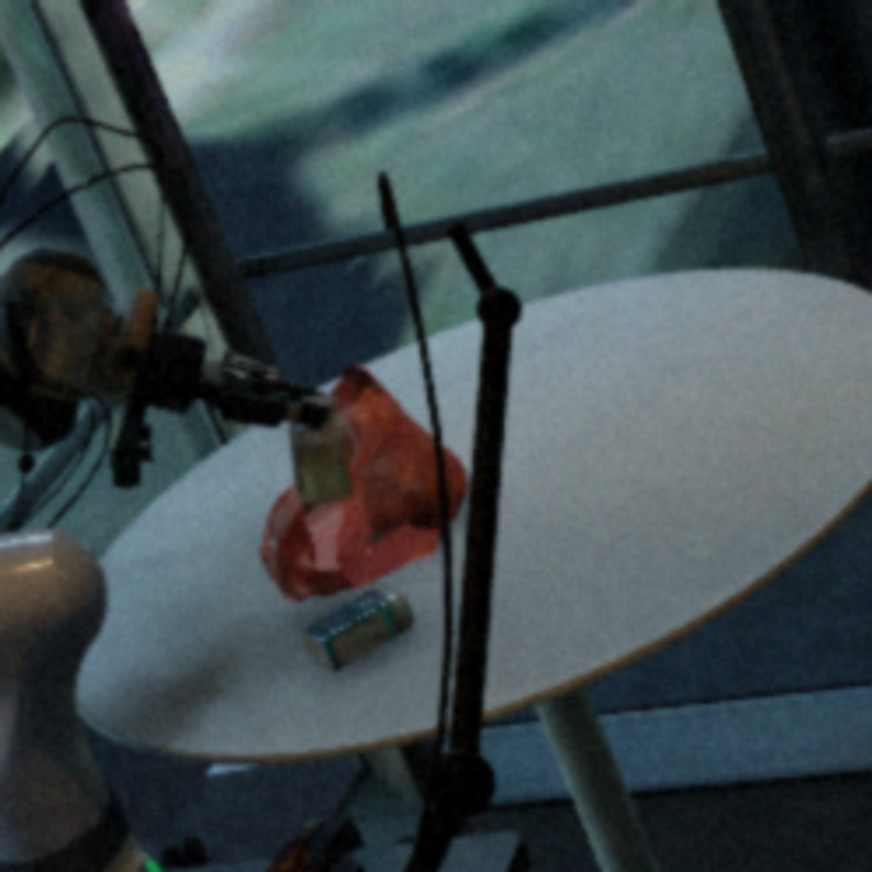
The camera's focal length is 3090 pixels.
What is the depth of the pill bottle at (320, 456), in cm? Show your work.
True span ≈ 7.5 cm
Edges: (317, 427), (326, 503)
Span in pixels = √((326 − 317)² + (503 − 427)²) = 77 px
Distance from the camera = focal length × true span / span in pixels = 3090 × 7.5 / 77 = 301.0 cm
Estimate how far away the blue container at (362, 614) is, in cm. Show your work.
True span ≈ 10.1 cm
Edges: (312, 654), (406, 599)
Span in pixels = √((406 − 312)² + (654 − 599)²) = 109 px
Distance from the camera = focal length × true span / span in pixels = 3090 × 10.1 / 109 = 286.3 cm
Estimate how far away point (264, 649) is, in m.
2.960
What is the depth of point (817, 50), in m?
3.941
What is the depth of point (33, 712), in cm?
241.9
